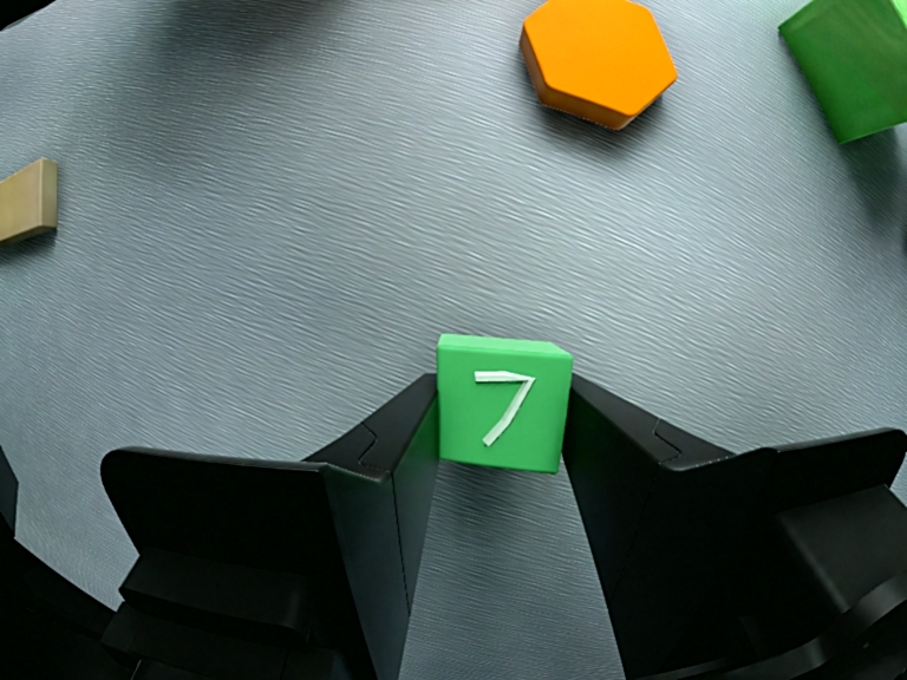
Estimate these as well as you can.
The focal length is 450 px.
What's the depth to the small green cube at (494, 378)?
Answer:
approx. 9.5 cm
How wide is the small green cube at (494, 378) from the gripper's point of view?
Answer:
approx. 2.8 cm
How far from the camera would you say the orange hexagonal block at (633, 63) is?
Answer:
approx. 11.6 cm
